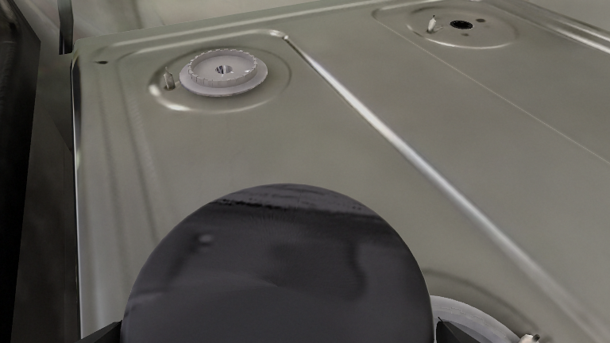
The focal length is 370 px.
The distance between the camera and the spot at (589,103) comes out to 27.7 cm.
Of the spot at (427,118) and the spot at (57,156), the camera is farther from the spot at (57,156).
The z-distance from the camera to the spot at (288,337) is 7.4 cm.
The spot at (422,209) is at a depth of 19.9 cm.
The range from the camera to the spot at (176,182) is 21.3 cm.
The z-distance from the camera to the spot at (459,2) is 43.8 cm.
